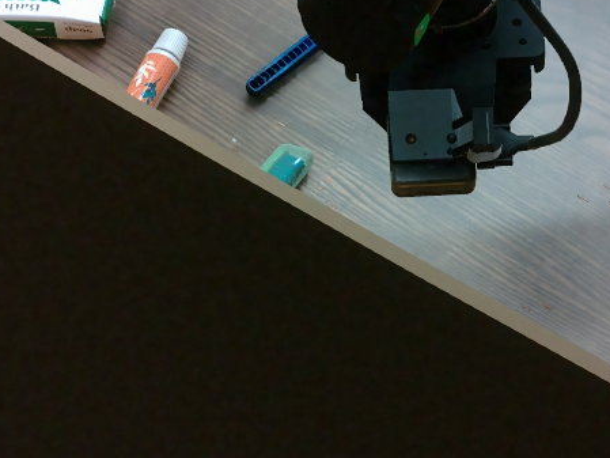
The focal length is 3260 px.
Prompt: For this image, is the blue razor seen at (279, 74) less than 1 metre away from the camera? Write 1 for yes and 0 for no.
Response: 0

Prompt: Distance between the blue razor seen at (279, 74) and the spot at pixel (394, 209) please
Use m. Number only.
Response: 0.12

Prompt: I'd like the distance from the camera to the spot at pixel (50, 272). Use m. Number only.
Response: 1.05

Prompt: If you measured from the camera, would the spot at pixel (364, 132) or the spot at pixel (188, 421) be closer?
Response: spot at pixel (188, 421)

